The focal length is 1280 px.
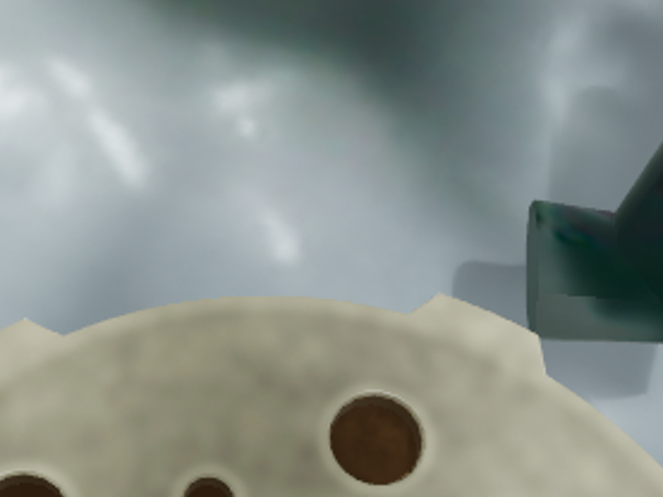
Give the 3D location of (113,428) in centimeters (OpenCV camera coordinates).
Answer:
(-2.1, 1.7, 12.3)

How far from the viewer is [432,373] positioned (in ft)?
0.424

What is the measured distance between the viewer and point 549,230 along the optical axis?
150mm

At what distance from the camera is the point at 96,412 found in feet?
0.404

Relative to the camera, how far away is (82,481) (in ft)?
0.393

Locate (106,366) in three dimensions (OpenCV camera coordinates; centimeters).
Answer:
(-2.2, 1.2, 12.5)

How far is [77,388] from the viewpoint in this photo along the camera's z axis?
12.4 centimetres

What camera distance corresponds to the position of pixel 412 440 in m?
0.131

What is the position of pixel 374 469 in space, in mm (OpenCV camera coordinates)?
(4, 22, 129)

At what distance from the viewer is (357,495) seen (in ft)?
0.402

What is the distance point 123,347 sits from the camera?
12.7 centimetres

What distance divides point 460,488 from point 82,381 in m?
0.038

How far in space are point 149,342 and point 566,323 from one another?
5.0 centimetres

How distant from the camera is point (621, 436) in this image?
0.422 feet
